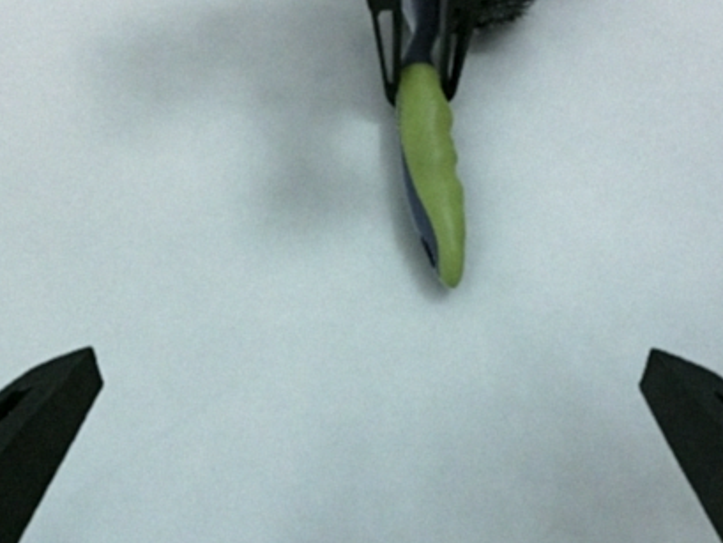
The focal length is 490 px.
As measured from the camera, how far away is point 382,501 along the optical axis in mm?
222

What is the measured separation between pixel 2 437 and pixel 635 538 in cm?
23.1

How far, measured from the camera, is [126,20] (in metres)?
0.289

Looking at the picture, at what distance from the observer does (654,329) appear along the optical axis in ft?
0.775

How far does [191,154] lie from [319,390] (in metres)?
0.142

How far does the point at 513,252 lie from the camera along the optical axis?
247 mm

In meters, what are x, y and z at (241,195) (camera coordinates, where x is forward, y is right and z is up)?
(0.258, -0.063, 0.044)

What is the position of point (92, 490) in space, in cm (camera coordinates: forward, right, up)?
(22.5, -11.2, -8.7)

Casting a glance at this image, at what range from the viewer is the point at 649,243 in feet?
0.810

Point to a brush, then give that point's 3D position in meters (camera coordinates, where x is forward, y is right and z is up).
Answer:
[428,152], at (0.230, 0.033, 0.060)

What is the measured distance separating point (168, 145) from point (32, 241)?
82 millimetres

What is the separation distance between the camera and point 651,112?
0.873 ft

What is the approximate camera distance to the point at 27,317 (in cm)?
24.4

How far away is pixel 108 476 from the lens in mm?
226
